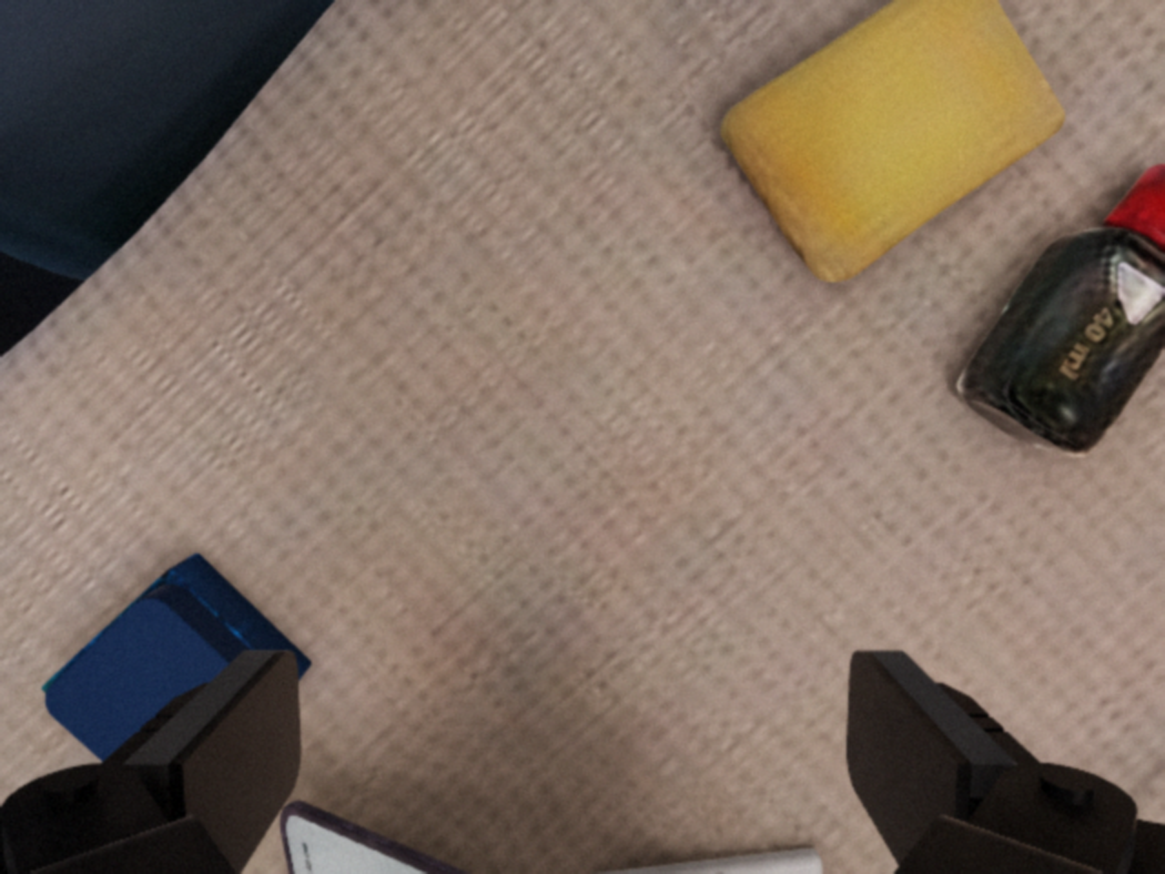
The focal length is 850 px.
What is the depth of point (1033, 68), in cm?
29.4
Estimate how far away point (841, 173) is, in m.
0.296
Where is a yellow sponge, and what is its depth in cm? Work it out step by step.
Pixel: (900, 159)
Edge pixels: (766, 208), (1021, 41)
Apparent size = sqrt((1021 - 766)^2 + (208 - 41)^2) = 305 px
Real size: about 10.2 cm
Distance from the camera = focal length * real size / apparent size = 850 * 10.2 / 305 = 28.4 cm
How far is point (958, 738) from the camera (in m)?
0.099
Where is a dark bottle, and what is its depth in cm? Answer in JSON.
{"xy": [1113, 301], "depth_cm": 29.6}
